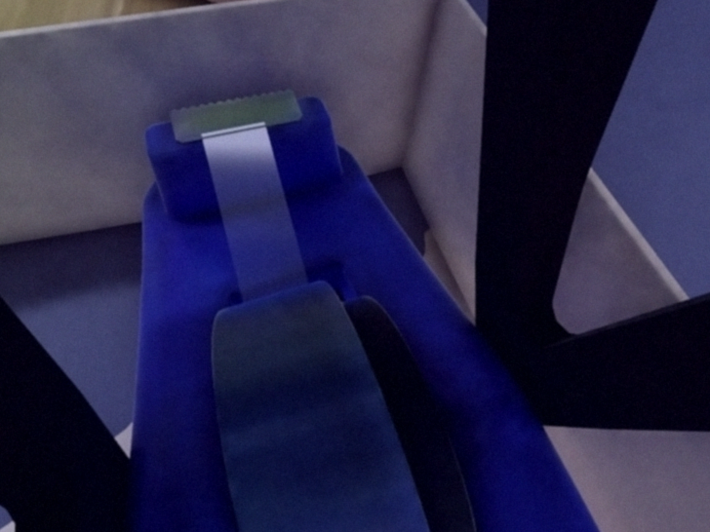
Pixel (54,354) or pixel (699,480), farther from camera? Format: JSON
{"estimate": "pixel (54,354)"}

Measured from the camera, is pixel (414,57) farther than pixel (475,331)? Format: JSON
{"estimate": true}

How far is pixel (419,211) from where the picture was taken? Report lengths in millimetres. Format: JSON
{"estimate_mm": 140}

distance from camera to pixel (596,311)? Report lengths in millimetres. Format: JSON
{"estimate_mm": 72}

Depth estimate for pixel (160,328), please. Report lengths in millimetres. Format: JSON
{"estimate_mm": 65}

